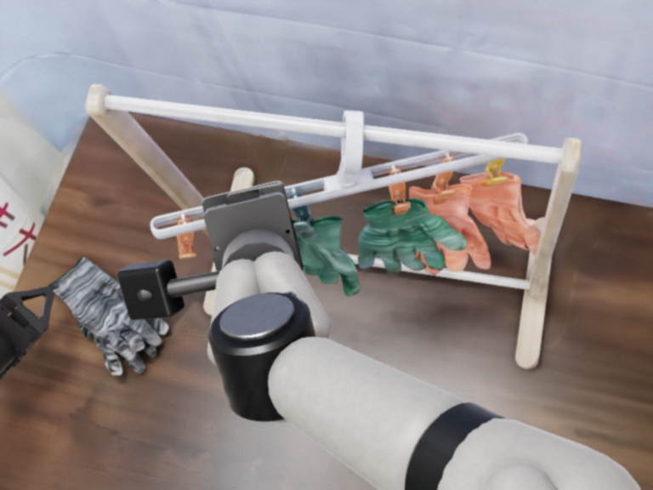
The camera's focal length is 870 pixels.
The camera depth at the wooden drying rack seen at (553, 224) is 84.6 cm.
Of the green glove seen at (373, 239) and the white plastic hanger seen at (353, 145), nearest the camera position is the white plastic hanger.
Looking through the camera, the gray striped glove seen at (88, 298) is about 121.2 cm away.
Along the camera's viewing axis, point (90, 474) is 115.1 cm out.
In the comparison between point (498, 185) and point (112, 398), the closer to the camera is point (498, 185).
Subtracting the depth of point (144, 296) from that of point (66, 186) gives 65.3 cm.
The distance between the lens and point (587, 344) is 112.0 cm.
